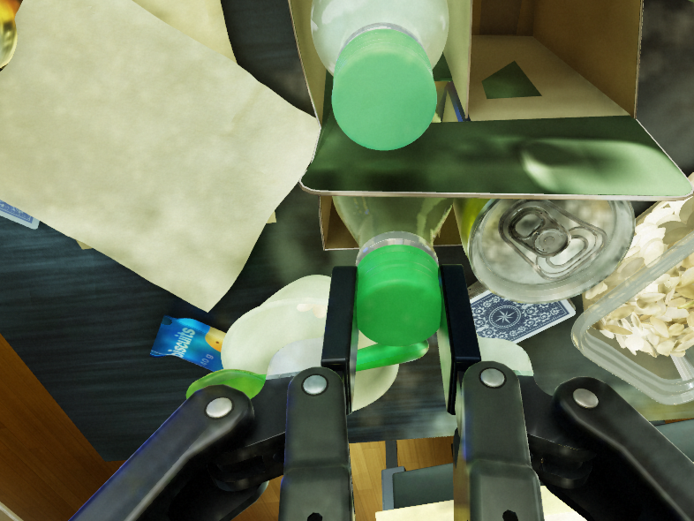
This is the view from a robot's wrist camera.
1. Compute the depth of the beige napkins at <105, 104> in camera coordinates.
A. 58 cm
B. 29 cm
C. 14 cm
B
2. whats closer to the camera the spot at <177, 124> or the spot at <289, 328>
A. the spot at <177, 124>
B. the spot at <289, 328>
A
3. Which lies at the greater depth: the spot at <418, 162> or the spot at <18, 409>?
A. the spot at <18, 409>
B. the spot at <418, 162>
A
